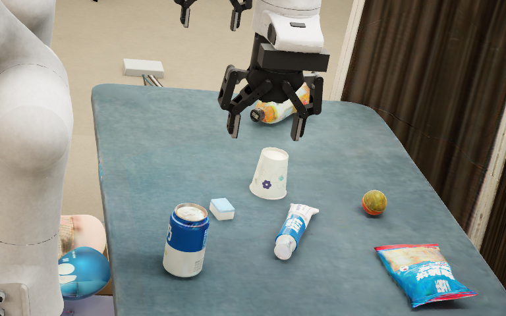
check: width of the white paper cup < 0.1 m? Yes.
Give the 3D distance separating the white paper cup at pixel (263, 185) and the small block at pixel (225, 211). 0.13 m.
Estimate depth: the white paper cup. 1.88 m.
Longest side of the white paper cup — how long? 0.10 m.
